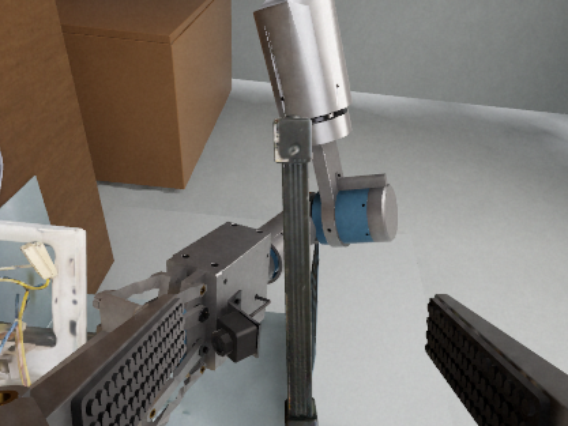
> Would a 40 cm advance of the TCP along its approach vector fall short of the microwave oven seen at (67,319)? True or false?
false
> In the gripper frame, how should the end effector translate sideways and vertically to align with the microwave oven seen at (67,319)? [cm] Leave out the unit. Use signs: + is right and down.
-18.5, 6.1
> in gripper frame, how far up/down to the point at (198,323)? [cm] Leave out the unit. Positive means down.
4.4
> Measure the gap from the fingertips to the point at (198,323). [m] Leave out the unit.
0.148
